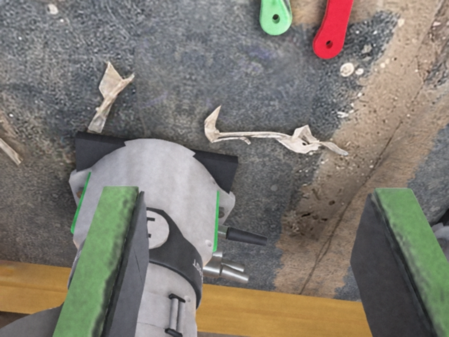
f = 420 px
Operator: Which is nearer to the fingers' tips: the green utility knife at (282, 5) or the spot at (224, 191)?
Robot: The green utility knife at (282, 5).
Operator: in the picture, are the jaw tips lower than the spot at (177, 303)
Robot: No.
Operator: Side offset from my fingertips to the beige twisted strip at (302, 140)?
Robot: Right 7.5 centimetres.
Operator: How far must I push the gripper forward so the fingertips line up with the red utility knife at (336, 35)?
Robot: Approximately 28.5 centimetres.
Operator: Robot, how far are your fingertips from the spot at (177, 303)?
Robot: Approximately 25.3 centimetres.
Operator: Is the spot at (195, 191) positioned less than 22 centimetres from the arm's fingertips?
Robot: No.
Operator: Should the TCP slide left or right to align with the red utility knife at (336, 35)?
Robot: Right.
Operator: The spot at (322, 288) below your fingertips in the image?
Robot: Yes.
